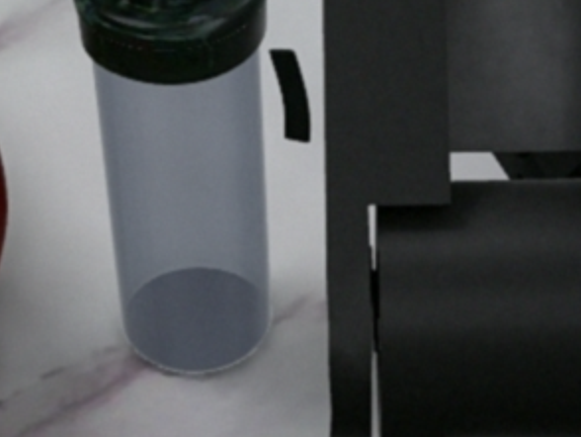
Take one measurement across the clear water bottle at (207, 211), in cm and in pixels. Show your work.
Real span ~ 6.6 cm
Endpoints: (110, 220), (266, 207)
Apparent span = sqrt((266 - 110)**2 + (220 - 207)**2) = 157 px
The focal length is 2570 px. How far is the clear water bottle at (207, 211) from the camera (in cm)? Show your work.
Depth = focal length * real span / apparent span = 2570 * 6.6 / 157 = 108.0 cm
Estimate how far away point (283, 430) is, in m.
1.10
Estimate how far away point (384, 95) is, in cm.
59.9
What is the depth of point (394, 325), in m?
0.59
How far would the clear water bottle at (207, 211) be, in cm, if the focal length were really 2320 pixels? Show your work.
Depth = focal length * real span / apparent span = 2320 * 6.6 / 157 = 97.5 cm
